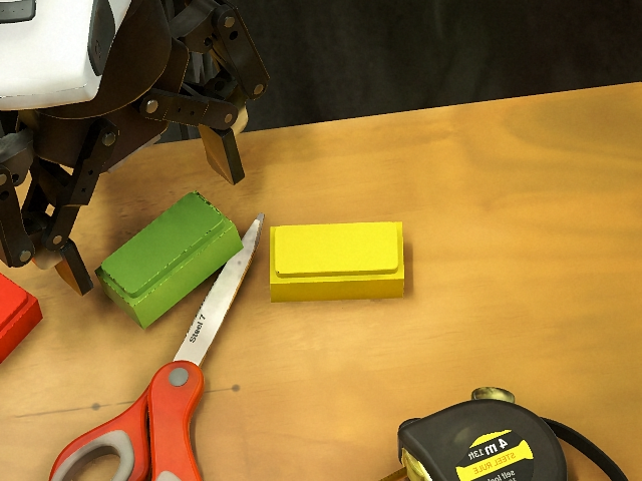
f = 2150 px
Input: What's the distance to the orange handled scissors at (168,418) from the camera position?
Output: About 98.7 cm
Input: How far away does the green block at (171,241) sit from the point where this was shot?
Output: About 101.6 cm
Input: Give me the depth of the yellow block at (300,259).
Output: About 101.3 cm
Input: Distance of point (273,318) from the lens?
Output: About 102.5 cm
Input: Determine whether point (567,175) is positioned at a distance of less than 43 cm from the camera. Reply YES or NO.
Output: NO
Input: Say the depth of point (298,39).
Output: About 217.8 cm
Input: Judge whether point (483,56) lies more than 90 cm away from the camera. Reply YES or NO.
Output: YES
